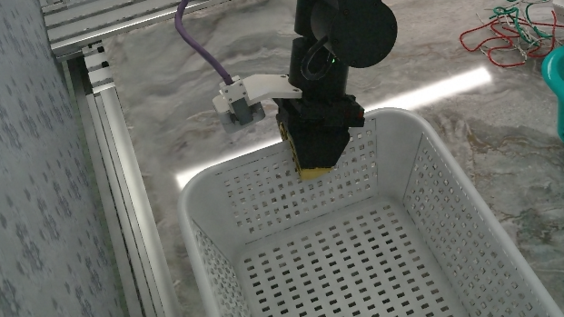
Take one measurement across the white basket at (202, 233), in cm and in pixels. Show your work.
Real size ≈ 28.5 cm
Edges: (177, 212), (492, 212)
Size in pixels = 492 - 177 = 315 px
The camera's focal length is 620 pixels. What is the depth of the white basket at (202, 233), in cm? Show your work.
Distance from the camera = focal length × real size / size in pixels = 620 × 28.5 / 315 = 56.1 cm
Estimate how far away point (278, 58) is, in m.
0.839
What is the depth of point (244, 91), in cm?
55.1
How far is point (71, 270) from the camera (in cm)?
55.3
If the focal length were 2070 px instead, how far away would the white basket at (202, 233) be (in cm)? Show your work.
Distance from the camera = focal length × real size / size in pixels = 2070 × 28.5 / 315 = 187.3 cm
